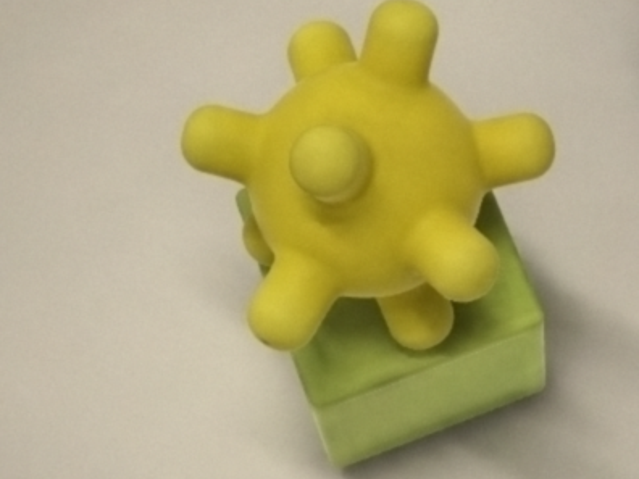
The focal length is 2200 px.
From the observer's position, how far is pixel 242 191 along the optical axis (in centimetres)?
49.5

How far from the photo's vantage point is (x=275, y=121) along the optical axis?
449 mm

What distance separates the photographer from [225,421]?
0.53 meters

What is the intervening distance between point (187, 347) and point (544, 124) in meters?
0.13

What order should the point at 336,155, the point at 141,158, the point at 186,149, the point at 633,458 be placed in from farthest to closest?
the point at 141,158, the point at 633,458, the point at 186,149, the point at 336,155

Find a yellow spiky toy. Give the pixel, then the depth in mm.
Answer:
(370, 163), 433 mm

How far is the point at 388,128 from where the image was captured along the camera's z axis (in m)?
0.44

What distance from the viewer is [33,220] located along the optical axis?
1.827 feet

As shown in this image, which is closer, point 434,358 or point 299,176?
point 299,176

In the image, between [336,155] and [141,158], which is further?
[141,158]

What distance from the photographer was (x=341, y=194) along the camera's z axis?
1.400 ft

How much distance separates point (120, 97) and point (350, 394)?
12.8cm

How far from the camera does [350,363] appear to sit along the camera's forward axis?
479 mm

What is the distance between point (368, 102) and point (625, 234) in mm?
123

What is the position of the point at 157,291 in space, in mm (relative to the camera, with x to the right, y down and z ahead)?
(-40, 13, 547)

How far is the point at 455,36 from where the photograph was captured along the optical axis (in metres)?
0.56

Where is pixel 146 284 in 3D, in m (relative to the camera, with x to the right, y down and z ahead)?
(-0.043, 0.011, 0.548)

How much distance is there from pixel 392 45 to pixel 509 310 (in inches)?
2.84
